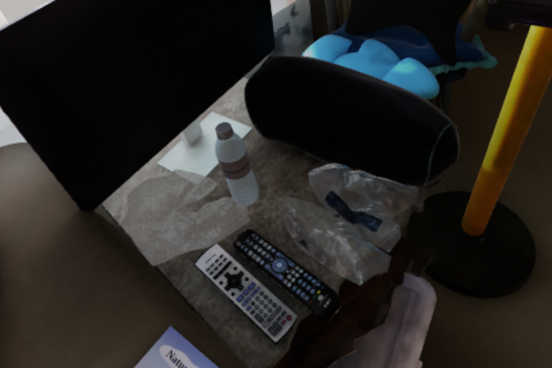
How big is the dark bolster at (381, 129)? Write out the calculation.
Physical span ≈ 41.6 cm
Endpoints: (245, 84), (458, 155)
Span in the image = √((458 - 245)² + (155 - 84)²) = 225 px
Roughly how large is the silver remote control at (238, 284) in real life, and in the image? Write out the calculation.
Physical span ≈ 19.3 cm
Endpoints: (204, 251), (288, 333)
Span in the image = √((288 - 204)² + (333 - 251)²) = 117 px
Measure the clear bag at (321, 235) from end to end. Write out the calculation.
Physical span ≈ 20.9 cm
Endpoints: (279, 208), (381, 273)
Span in the image = √((381 - 279)² + (273 - 208)²) = 121 px
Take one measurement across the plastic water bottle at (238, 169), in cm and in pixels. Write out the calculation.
Physical span ≈ 5.1 cm
Endpoints: (224, 175), (251, 165)
Span in the image = √((251 - 224)² + (175 - 165)²) = 29 px
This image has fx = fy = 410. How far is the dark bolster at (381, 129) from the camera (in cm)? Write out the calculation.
Distance from the camera = focal length × physical span / span in the image = 410 × 41.6 / 225 = 75.8 cm
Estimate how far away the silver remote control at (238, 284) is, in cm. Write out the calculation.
Distance from the camera = focal length × physical span / span in the image = 410 × 19.3 / 117 = 67.6 cm
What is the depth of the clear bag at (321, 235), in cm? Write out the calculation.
Distance from the camera = focal length × physical span / span in the image = 410 × 20.9 / 121 = 70.8 cm
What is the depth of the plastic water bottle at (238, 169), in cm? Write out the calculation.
Distance from the camera = focal length × physical span / span in the image = 410 × 5.1 / 29 = 72.1 cm
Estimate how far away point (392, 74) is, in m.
1.097
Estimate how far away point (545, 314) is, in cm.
108.5
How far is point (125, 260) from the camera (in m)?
0.628
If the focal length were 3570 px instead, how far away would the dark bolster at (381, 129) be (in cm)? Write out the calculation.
Distance from the camera = focal length × physical span / span in the image = 3570 × 41.6 / 225 = 660.1 cm
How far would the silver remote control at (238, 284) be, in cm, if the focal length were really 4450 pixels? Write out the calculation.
Distance from the camera = focal length × physical span / span in the image = 4450 × 19.3 / 117 = 734.1 cm
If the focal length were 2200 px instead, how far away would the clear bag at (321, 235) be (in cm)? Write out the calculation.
Distance from the camera = focal length × physical span / span in the image = 2200 × 20.9 / 121 = 380.0 cm
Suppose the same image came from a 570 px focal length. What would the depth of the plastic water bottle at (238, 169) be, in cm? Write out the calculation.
Distance from the camera = focal length × physical span / span in the image = 570 × 5.1 / 29 = 100.2 cm
